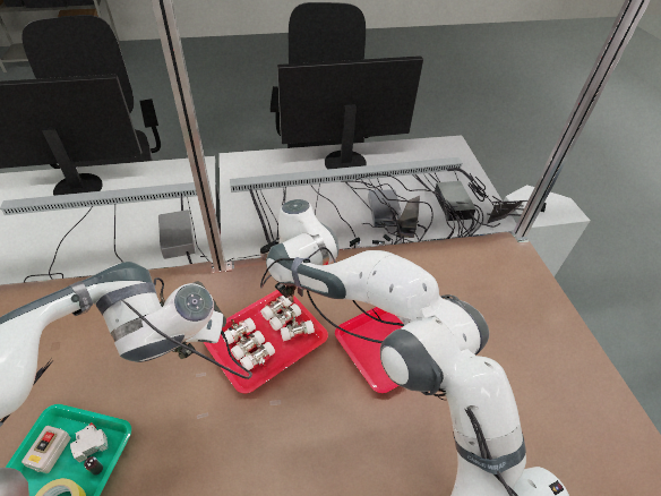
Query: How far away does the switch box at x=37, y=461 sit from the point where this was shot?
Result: As far as I can tell, the switch box at x=37, y=461 is 109.2 centimetres from the camera.
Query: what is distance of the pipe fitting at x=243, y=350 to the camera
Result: As far as I can tell, the pipe fitting at x=243, y=350 is 134.2 centimetres from the camera.
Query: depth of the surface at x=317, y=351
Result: The depth of the surface at x=317, y=351 is 140.1 centimetres.
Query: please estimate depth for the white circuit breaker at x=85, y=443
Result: In camera coordinates, the white circuit breaker at x=85, y=443 has a depth of 114.1 centimetres.
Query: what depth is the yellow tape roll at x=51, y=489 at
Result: The image puts the yellow tape roll at x=51, y=489 at a depth of 105.5 centimetres.
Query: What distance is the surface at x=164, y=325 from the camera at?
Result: The estimated depth of the surface at x=164, y=325 from the camera is 75.8 centimetres.
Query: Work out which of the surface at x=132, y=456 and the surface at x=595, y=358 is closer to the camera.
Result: Looking at the surface at x=132, y=456 and the surface at x=595, y=358, the camera sits closer to the surface at x=132, y=456.
